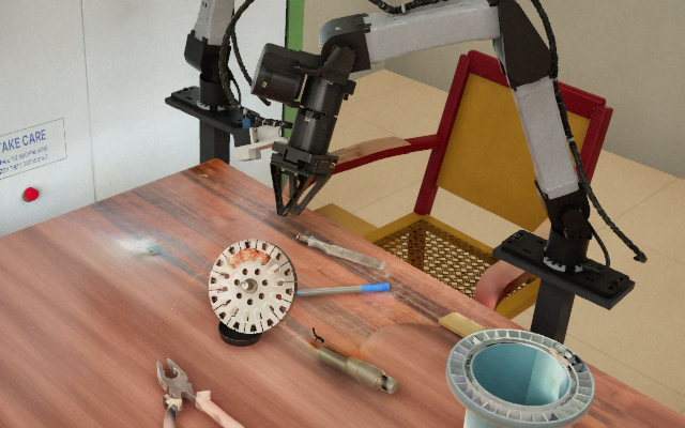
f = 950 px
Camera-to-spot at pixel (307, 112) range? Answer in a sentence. The distance between the camera and the spot at pixel (307, 112) comes out to 1.32 metres.
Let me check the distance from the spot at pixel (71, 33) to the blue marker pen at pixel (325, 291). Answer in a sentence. Going straight from the spot at pixel (71, 33) to the blue marker pen at pixel (325, 291) covers 0.83 metres.
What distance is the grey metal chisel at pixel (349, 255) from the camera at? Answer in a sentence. The depth of the grey metal chisel at pixel (349, 255) is 1.50 metres.
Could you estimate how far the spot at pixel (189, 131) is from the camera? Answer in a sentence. The camera sees the spot at pixel (189, 131) at a depth of 2.21 metres.
